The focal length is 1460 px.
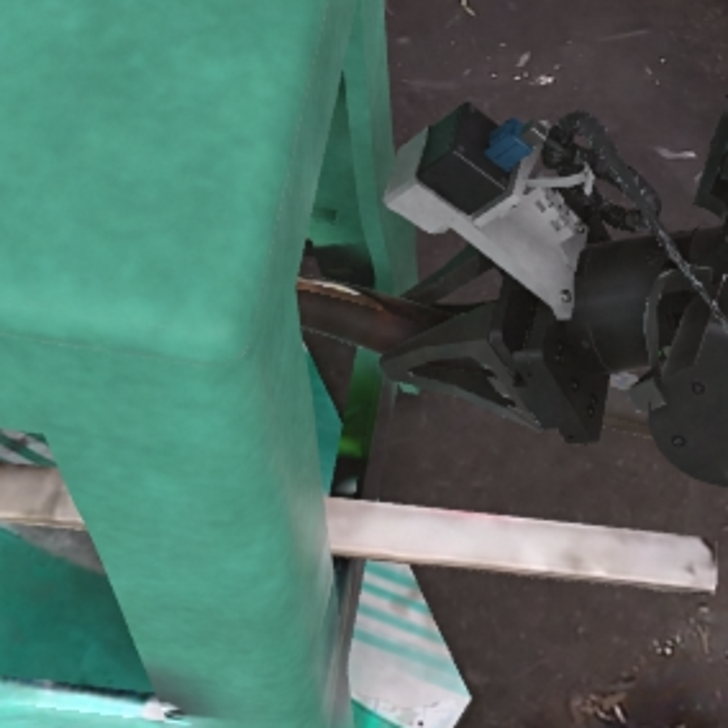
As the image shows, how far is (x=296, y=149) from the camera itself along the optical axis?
0.45 metres

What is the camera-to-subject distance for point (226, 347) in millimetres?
394

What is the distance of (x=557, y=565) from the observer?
677 millimetres

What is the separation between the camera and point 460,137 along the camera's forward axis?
0.56 m

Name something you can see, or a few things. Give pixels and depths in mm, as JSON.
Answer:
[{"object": "long wooden strip", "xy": [637, 567], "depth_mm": 677}]

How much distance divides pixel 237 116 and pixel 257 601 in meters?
0.19

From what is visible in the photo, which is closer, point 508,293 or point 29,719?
point 508,293

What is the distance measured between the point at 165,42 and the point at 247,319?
0.10 metres

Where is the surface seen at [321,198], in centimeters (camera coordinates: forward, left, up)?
(79.4, 2.2, 8.9)

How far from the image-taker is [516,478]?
33.76 inches

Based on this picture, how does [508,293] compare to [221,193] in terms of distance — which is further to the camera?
[508,293]

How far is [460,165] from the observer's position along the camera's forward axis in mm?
562

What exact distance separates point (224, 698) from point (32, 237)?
0.886 feet

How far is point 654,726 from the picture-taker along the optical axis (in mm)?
780

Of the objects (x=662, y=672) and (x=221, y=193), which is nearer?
(x=221, y=193)

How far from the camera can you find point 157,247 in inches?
15.77

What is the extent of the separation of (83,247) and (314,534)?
20.3cm

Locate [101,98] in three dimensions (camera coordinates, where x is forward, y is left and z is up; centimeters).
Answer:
(42.6, 7.3, 7.5)
